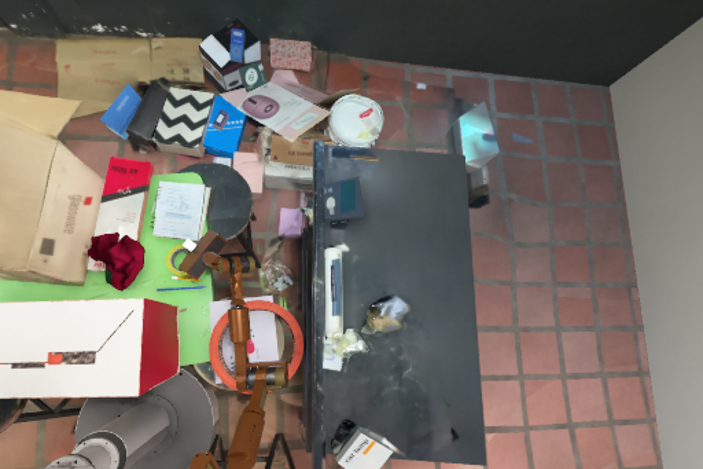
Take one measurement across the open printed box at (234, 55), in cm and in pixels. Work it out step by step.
Real size ≈ 36.5 cm
Endpoints: (207, 76), (257, 38)
Size in the image = √((257 - 207)² + (76 - 38)²) = 63 px
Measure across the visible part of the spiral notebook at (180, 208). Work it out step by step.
Real size ≈ 20.5 cm
Endpoints: (177, 239), (183, 183)
Size in the image = √((183 - 177)² + (239 - 183)²) = 56 px
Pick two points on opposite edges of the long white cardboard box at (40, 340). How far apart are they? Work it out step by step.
Real size ≈ 24.6 cm
Endpoints: (40, 301), (41, 397)
Size in the image = √((41 - 40)² + (397 - 301)²) = 96 px
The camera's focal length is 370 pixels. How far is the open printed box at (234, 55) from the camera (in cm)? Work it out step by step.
Depth = focal length · real size / size in the image = 370 · 36.5 / 63 = 214.4 cm
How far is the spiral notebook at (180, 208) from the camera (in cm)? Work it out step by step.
Depth = focal length · real size / size in the image = 370 · 20.5 / 56 = 135.4 cm
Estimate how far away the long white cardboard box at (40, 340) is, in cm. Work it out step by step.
Depth = focal length · real size / size in the image = 370 · 24.6 / 96 = 94.8 cm
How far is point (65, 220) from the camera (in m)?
1.079
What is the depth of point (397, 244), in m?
1.042
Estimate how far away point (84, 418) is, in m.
1.504
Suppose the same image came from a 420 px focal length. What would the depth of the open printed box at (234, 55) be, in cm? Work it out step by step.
Depth = focal length · real size / size in the image = 420 · 36.5 / 63 = 243.3 cm
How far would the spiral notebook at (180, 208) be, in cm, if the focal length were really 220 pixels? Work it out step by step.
Depth = focal length · real size / size in the image = 220 · 20.5 / 56 = 80.5 cm
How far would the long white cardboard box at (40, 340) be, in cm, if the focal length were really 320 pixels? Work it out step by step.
Depth = focal length · real size / size in the image = 320 · 24.6 / 96 = 82.0 cm
